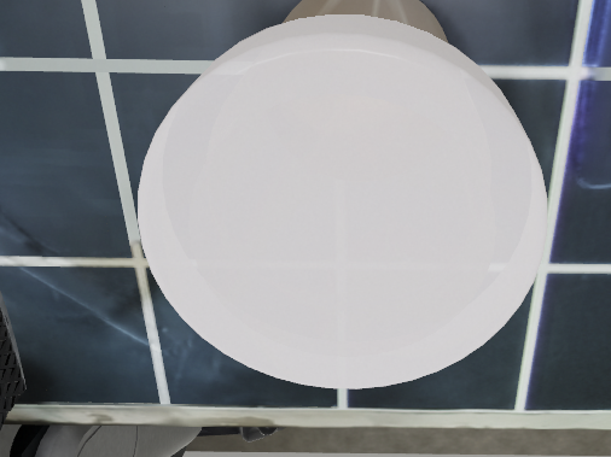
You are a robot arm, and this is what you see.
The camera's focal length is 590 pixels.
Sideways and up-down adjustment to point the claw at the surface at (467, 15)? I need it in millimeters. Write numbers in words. Forty-three millimetres right and twenty-two millimetres up
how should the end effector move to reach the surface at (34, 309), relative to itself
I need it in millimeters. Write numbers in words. One hundred sixty-nine millimetres left, one hundred twenty-six millimetres down and one hundred thirty-five millimetres forward
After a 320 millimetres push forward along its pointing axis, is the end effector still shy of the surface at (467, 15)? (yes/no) No
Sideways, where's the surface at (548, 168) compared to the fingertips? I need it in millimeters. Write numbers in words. Eighty-three millimetres right
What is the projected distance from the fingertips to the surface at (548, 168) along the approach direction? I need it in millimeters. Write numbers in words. One hundred thirty-five millimetres
